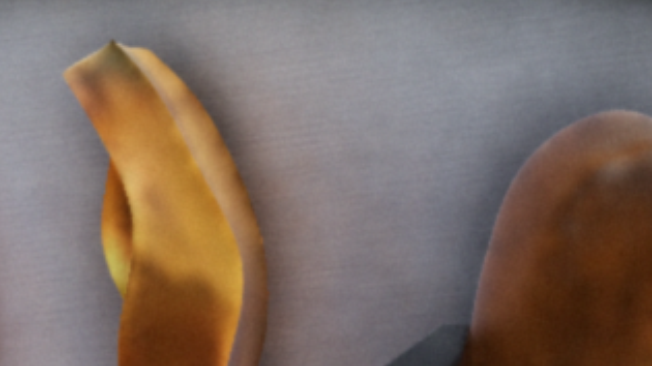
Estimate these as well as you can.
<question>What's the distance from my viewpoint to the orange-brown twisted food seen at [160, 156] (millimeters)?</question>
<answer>114 millimeters</answer>
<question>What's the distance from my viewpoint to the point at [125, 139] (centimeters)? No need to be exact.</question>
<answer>11 centimeters</answer>
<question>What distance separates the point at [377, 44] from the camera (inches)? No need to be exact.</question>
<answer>5 inches</answer>
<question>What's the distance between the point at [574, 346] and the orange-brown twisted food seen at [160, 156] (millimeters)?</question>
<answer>63 millimeters</answer>
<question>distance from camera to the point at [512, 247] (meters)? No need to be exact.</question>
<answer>0.09 meters</answer>
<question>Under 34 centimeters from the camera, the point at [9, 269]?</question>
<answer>Yep</answer>
